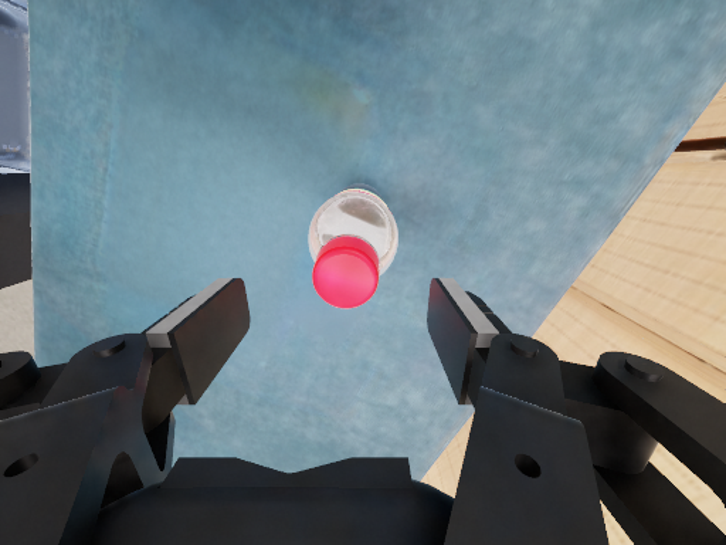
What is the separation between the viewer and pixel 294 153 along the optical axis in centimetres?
32.2

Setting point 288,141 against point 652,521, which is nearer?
point 652,521

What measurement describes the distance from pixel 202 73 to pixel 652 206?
1259 millimetres

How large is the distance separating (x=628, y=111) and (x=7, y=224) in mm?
887

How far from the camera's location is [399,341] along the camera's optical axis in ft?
1.355

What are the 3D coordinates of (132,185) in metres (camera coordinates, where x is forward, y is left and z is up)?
(0.338, 0.290, 0.110)

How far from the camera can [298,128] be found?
12.31 inches

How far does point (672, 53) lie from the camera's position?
0.926 ft

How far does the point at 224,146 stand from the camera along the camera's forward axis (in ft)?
1.052

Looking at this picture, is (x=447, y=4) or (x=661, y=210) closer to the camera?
(x=447, y=4)

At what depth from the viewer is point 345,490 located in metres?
0.032

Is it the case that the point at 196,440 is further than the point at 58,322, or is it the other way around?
the point at 196,440

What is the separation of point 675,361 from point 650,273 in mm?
268

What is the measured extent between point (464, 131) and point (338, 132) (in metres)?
0.146

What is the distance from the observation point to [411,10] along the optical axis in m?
0.273

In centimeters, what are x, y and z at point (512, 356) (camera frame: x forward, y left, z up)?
(5.2, -2.9, -1.6)

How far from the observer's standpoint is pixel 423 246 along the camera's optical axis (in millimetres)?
360
